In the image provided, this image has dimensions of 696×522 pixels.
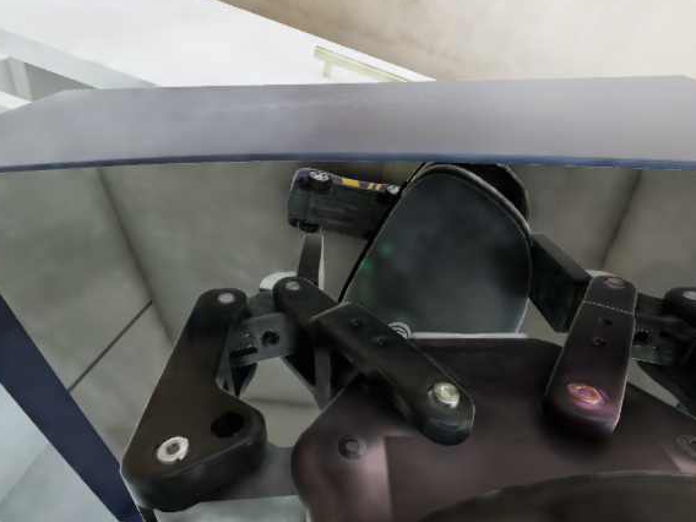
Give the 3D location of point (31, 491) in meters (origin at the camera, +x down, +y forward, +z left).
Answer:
(0.274, 0.448, 0.375)

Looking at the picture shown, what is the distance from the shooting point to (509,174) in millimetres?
170

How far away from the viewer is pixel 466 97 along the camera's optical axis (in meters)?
0.151

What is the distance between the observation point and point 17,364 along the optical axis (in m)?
0.194

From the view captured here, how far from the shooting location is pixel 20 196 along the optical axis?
0.628 feet

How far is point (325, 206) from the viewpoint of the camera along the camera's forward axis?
0.206 m

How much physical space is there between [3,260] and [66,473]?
43.1 centimetres

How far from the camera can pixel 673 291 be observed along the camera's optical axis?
4.44 inches

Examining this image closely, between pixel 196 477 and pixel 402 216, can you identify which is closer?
pixel 196 477

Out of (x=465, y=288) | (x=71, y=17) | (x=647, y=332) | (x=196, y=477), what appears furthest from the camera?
(x=71, y=17)

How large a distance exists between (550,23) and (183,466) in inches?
23.74

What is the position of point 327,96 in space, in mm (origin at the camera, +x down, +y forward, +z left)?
(-69, 166, 9)

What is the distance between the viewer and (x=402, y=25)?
51.8 centimetres

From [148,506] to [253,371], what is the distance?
0.172 feet

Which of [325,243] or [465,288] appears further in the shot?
[325,243]

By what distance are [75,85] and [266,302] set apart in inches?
12.78

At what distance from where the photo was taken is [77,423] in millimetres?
232

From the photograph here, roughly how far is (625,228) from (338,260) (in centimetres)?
15.7

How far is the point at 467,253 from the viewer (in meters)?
0.143

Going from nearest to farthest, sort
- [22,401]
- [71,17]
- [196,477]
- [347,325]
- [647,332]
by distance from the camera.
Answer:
[196,477] → [347,325] → [647,332] → [22,401] → [71,17]

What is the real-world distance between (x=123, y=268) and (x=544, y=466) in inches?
10.86

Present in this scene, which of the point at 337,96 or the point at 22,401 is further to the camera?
the point at 22,401

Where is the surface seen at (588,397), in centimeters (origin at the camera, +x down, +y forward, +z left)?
(2.5, 7.3, -4.5)
